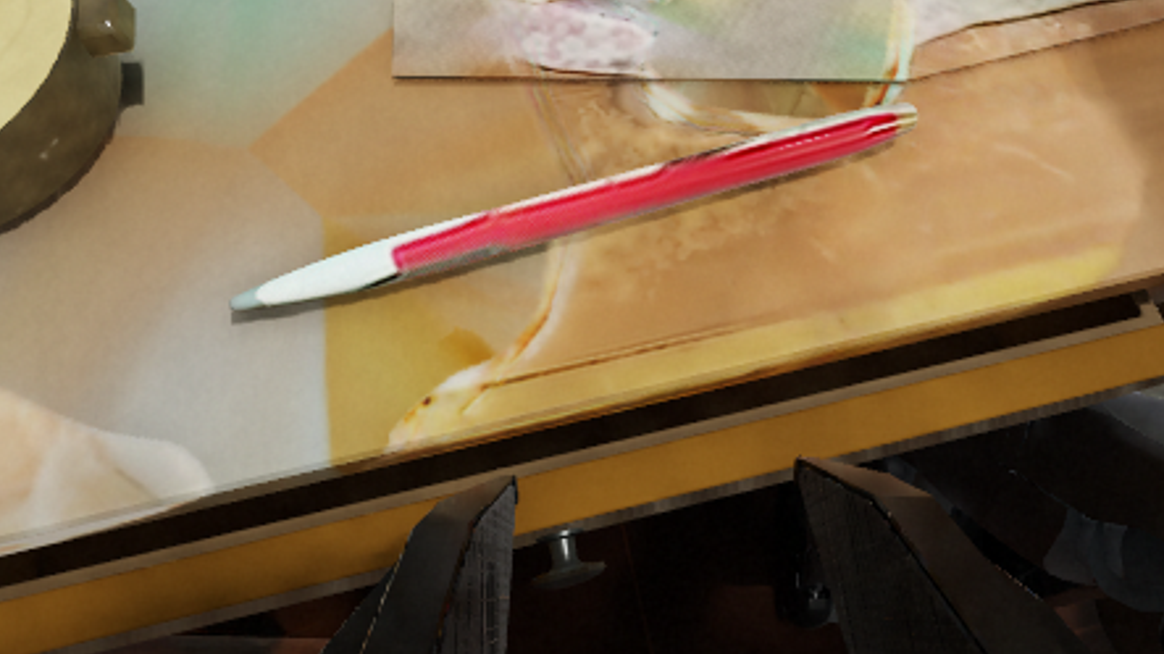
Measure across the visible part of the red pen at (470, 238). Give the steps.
Real size ≈ 16.3 cm
Opposite edges: (228, 307), (916, 113)
Size in the image = √((916 - 228)² + (307 - 113)²) = 715 px
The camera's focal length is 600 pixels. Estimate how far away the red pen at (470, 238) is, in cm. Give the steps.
Distance from the camera = focal length × real size / size in the image = 600 × 16.3 / 715 = 13.7 cm
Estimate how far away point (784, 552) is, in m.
0.801
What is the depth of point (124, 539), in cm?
21.0
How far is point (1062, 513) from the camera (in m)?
0.288
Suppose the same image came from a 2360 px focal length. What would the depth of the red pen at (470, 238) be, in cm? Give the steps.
Distance from the camera = focal length × real size / size in the image = 2360 × 16.3 / 715 = 53.8 cm
